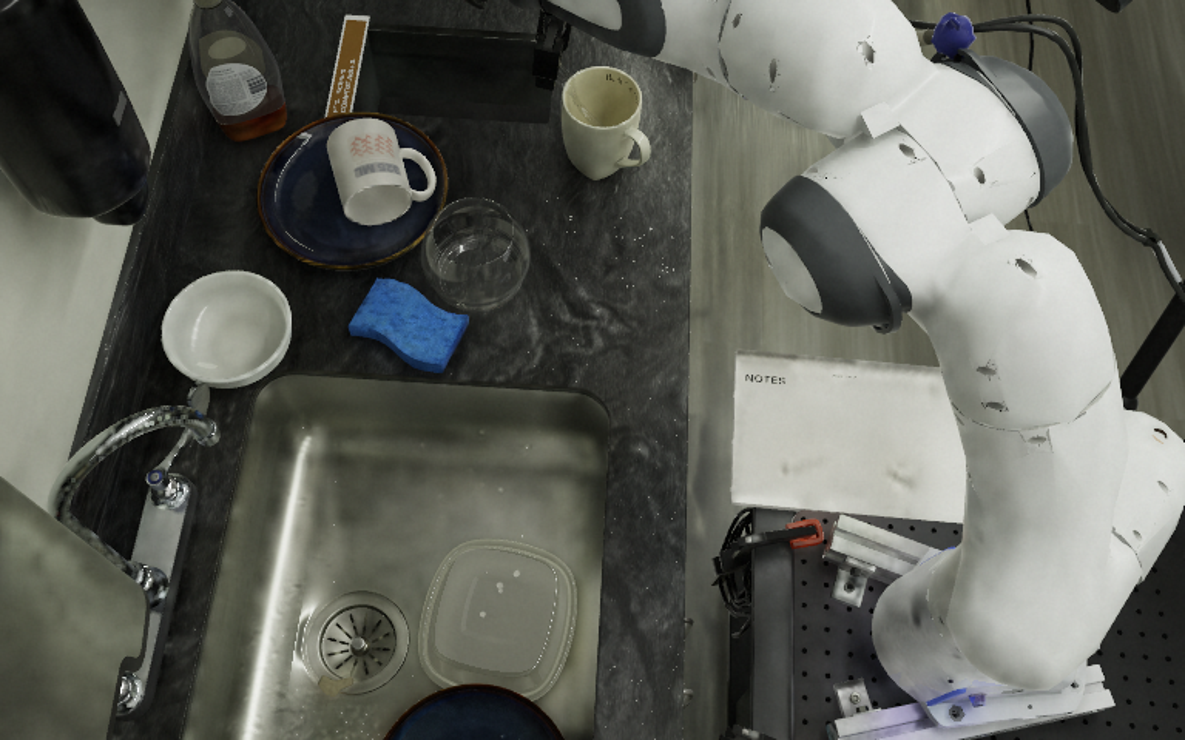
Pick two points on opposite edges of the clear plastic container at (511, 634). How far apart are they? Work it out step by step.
Physical span: about 17.4 cm
Opposite edges: (423, 606), (573, 628)
Span in the image = sqrt((573 - 423)^2 + (628 - 606)^2) = 152 px
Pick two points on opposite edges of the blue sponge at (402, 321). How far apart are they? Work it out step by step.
Physical span: about 11.9 cm
Opposite edges: (362, 301), (455, 348)
Span in the image = sqrt((455 - 362)^2 + (348 - 301)^2) = 104 px
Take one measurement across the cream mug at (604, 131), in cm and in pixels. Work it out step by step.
Physical span: about 13.0 cm
Opposite edges: (594, 66), (611, 174)
Span in the image = sqrt((611 - 594)^2 + (174 - 66)^2) = 109 px
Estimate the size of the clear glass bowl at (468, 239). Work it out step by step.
Physical span: about 12.4 cm
Opposite edges: (435, 214), (515, 294)
Span in the image = sqrt((515 - 435)^2 + (294 - 214)^2) = 113 px
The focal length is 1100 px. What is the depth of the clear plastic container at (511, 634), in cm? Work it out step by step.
Distance from the camera = focal length * physical span / span in the image = 1100 * 17.4 / 152 = 125.9 cm
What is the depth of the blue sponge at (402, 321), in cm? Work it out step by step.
Distance from the camera = focal length * physical span / span in the image = 1100 * 11.9 / 104 = 125.9 cm
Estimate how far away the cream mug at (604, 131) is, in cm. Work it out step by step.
Distance from the camera = focal length * physical span / span in the image = 1100 * 13.0 / 109 = 131.2 cm
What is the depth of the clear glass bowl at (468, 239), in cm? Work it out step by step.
Distance from the camera = focal length * physical span / span in the image = 1100 * 12.4 / 113 = 120.7 cm
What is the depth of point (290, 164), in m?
1.327
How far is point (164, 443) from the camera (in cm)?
117.8
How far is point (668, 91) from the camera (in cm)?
141.3
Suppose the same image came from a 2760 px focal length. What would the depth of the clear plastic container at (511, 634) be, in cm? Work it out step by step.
Distance from the camera = focal length * physical span / span in the image = 2760 * 17.4 / 152 = 315.9 cm
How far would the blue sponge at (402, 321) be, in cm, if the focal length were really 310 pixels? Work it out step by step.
Distance from the camera = focal length * physical span / span in the image = 310 * 11.9 / 104 = 35.5 cm
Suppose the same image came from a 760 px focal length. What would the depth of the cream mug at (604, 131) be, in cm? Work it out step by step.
Distance from the camera = focal length * physical span / span in the image = 760 * 13.0 / 109 = 90.6 cm
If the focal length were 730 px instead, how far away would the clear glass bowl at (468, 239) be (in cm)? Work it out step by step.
Distance from the camera = focal length * physical span / span in the image = 730 * 12.4 / 113 = 80.1 cm
